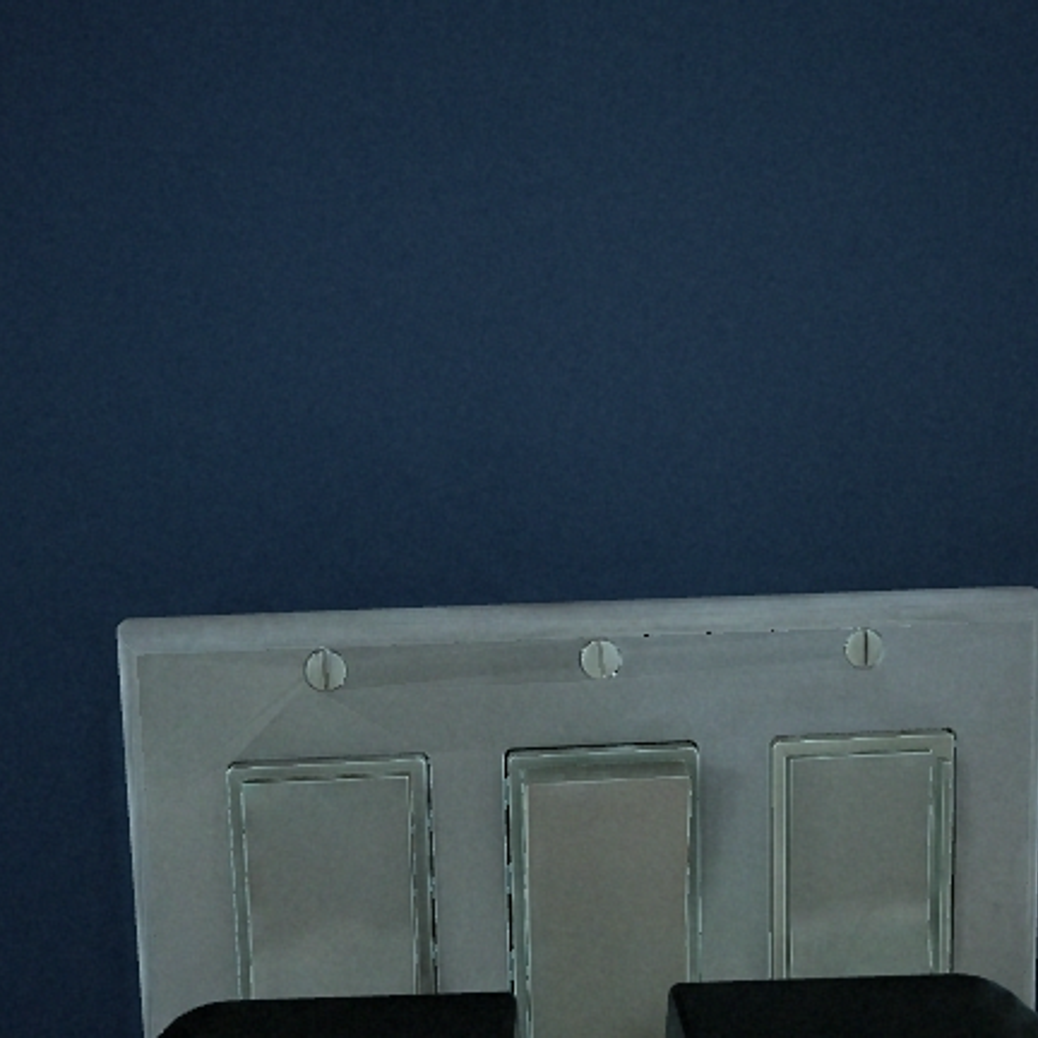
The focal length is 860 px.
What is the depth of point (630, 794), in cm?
14.3
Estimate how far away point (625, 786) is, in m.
0.143
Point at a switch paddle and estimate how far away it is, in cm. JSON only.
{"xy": [301, 856], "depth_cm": 14.4}
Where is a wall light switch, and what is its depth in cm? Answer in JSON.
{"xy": [945, 666], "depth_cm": 15.0}
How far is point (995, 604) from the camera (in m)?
0.152
